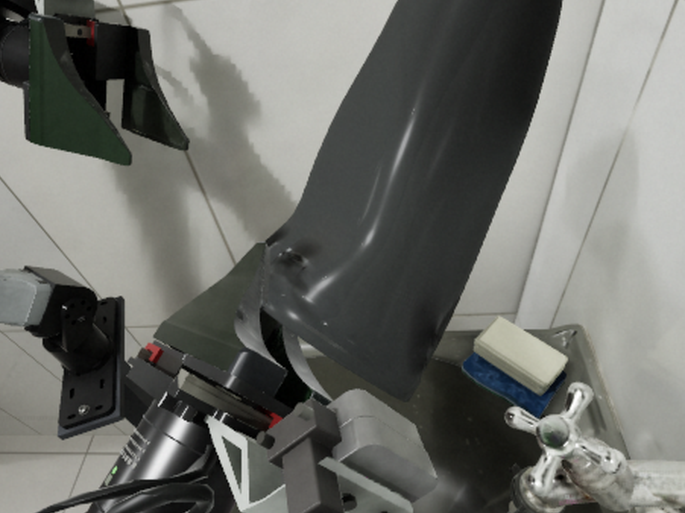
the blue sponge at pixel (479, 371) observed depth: 559 millimeters
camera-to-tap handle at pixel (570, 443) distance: 219 millimeters
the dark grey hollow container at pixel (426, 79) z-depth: 232 millimeters
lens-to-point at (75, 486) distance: 1410 millimeters
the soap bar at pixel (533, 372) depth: 525 millimeters
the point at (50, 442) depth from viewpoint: 1518 millimeters
